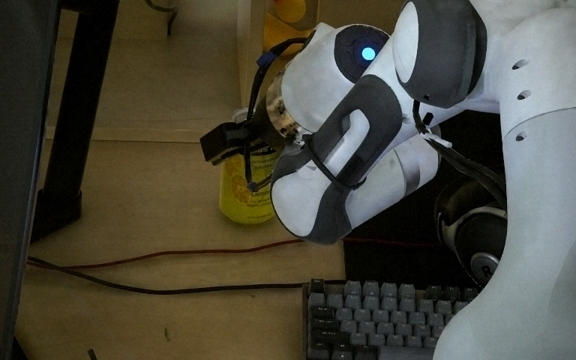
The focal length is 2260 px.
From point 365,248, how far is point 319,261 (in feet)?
0.191

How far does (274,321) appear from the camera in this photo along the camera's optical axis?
7.832 ft

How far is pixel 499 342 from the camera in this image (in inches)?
64.96

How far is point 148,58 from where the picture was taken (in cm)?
284.1

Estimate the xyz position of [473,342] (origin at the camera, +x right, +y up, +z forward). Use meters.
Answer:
(0.136, -0.119, 1.652)

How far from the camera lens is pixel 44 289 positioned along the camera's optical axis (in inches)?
94.89

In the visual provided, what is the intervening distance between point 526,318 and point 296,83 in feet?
2.182

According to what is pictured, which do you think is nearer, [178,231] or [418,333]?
[418,333]

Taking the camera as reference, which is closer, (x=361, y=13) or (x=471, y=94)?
(x=471, y=94)

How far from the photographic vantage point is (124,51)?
285.2 cm

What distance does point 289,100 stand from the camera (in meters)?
2.299

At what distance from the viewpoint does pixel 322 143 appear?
7.029ft

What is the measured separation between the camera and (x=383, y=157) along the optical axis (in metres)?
2.220

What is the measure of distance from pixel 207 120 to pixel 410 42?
2.886ft

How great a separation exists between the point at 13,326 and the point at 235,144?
451 mm

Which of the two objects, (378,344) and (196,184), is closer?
(378,344)

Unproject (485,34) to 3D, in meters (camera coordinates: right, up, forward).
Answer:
(0.160, 0.118, 1.829)
